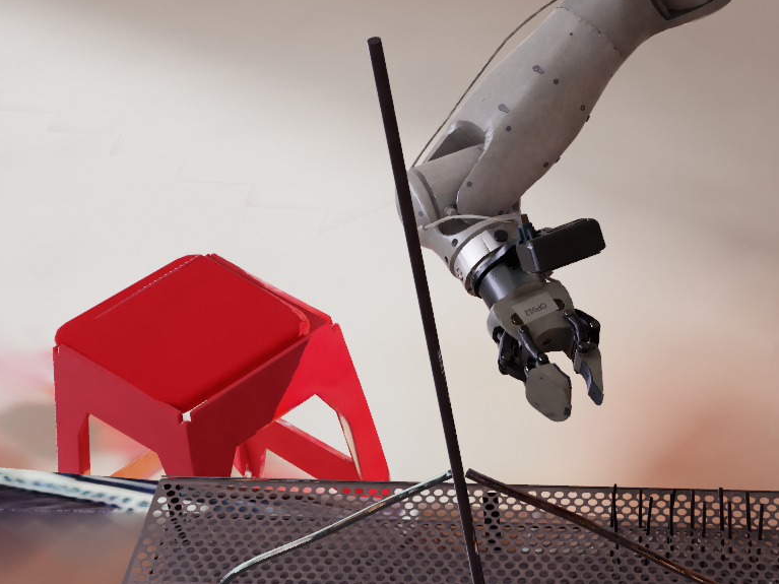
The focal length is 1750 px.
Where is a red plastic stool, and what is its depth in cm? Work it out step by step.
Location: (263, 336)
Endpoints: (52, 366), (354, 367)
Span in pixels = √((354 − 52)² + (367 − 366)²) = 302 px
Actual span ≈ 36.1 cm
Depth = focal length × actual span / span in pixels = 1750 × 36.1 / 302 = 209.2 cm
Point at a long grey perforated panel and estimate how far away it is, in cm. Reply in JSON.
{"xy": [535, 571], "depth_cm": 147.6}
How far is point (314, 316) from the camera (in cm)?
211.6
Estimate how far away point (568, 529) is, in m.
1.51
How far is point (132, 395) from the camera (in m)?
2.01
